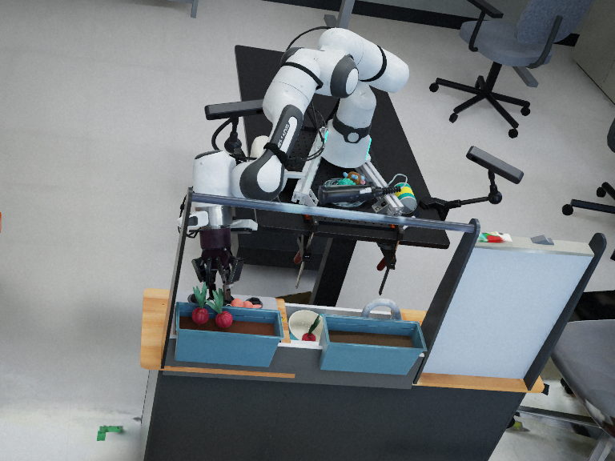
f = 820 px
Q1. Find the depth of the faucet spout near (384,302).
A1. 7 feet

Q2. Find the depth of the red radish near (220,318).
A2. 7 feet

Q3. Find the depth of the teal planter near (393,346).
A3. 7 feet

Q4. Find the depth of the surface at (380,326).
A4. 7 feet

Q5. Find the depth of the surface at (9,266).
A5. 10 feet

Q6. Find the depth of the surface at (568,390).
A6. 10 feet

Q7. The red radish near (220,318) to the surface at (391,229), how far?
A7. 2 feet

